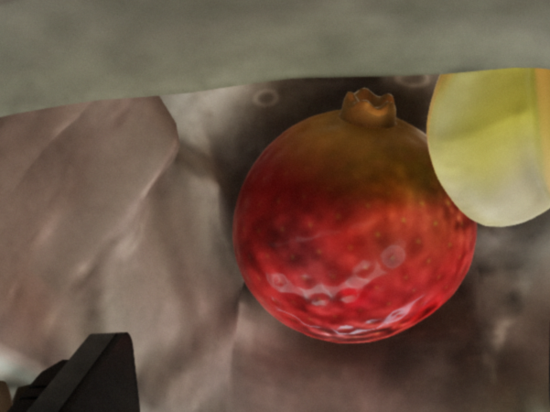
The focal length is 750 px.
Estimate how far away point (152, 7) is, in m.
0.06
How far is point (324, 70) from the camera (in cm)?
6.8
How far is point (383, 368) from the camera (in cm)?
25.2
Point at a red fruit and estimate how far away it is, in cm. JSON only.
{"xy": [350, 211], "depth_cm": 20.0}
